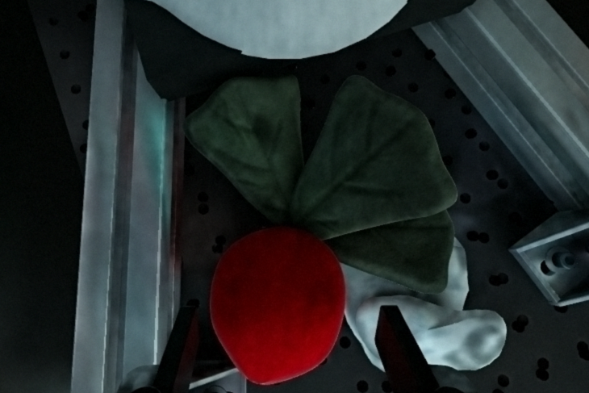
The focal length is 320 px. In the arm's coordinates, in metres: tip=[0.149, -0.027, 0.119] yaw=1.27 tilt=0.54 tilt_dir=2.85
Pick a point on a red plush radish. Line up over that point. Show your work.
Red plush radish: pixel (373, 138)
Going straight down, the gripper lands at: (283, 293)
Gap right in the picture ~ 0.034 m
Gap up in the picture ~ 0.071 m
Picture right, in the arm's axes = (cos(yaw), sin(yaw)) = (cos(1.27), sin(1.27)) = (0.296, 0.955)
Picture up, in the arm's axes = (-sin(yaw), cos(yaw)) = (-0.955, 0.296)
Move = gap right * picture right + gap up * picture up = 0.034 * (0.296, 0.955) + 0.071 * (-0.955, 0.296) = (-0.058, 0.053) m
Goal = tip + move = (0.149, -0.027) + (-0.058, 0.053) = (0.091, 0.026) m
Length of the move = sqrt((-0.058)**2 + 0.053**2) = 0.079 m
Already lined up (within 0.02 m)? 0.079 >= 0.02, so no
